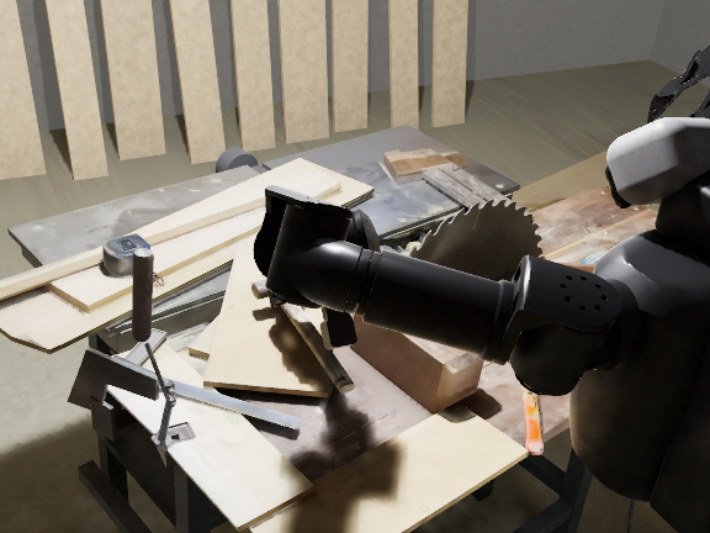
**camera to the point at [244, 358] distance pls
(in meters) Round it.**
about 1.5 meters

**What's the depth to the steel square at [239, 406] in meters? Round it.**
about 1.5 meters

**nearer the camera? the point at [78, 410] or the light plywood board at [471, 455]**
the light plywood board at [471, 455]

**From this vantage point, how far off is the point at [227, 301] in meters? Round it.**
about 1.7 meters

**Which of the point at [629, 204] and the point at [192, 444] is at the front, depth-wise?**
the point at [629, 204]

**Calculate the distance from the light plywood board at [471, 455] to the steel square at [239, 406]. (in meters) Round it.**
about 0.4 meters

